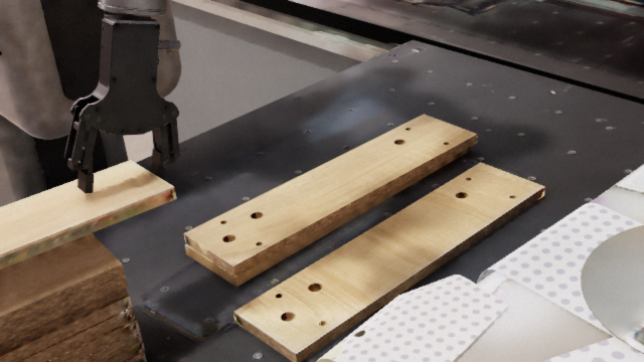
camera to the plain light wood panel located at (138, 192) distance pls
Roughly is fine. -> The depth is 76 cm.
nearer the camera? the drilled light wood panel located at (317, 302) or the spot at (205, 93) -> Pretty sure it's the drilled light wood panel located at (317, 302).
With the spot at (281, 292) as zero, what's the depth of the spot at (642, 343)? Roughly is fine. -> Close to -25 cm.
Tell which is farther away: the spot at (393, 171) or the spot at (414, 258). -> The spot at (393, 171) is more distant.
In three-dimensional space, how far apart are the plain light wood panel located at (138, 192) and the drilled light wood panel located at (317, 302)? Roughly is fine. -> Just about 20 cm.
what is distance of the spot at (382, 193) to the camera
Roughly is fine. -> Depth: 99 cm.
